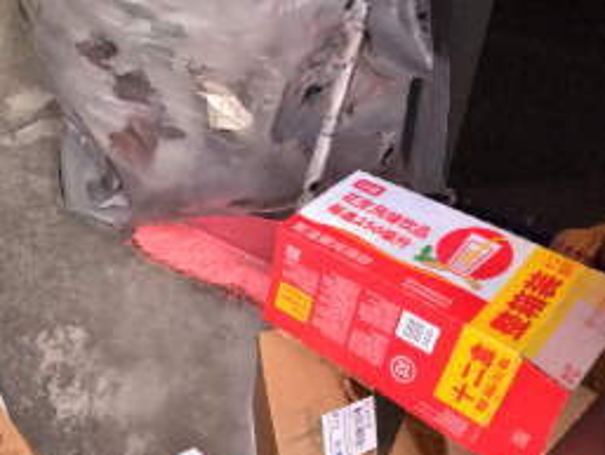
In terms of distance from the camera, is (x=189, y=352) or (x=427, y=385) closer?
(x=427, y=385)

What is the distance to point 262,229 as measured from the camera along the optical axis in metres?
2.706

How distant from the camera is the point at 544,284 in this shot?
7.903ft

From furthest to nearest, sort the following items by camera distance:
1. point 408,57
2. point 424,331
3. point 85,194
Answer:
point 85,194, point 408,57, point 424,331

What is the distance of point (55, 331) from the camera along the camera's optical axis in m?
2.665

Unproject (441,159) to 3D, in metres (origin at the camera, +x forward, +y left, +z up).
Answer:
(2.660, -0.179, 0.088)

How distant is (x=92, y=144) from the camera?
2786 millimetres

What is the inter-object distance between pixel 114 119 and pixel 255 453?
0.471 m

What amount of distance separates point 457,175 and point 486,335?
0.361 meters

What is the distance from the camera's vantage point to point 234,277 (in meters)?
2.708

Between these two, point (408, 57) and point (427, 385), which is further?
point (408, 57)

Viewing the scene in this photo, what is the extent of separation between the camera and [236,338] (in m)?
2.681

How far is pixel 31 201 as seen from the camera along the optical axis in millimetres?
2786

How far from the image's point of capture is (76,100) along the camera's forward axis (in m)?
2.698

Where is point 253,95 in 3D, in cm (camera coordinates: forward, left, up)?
(256.6, 6.2, 16.5)

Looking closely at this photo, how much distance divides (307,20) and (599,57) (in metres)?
0.354

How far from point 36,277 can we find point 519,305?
2.258 ft
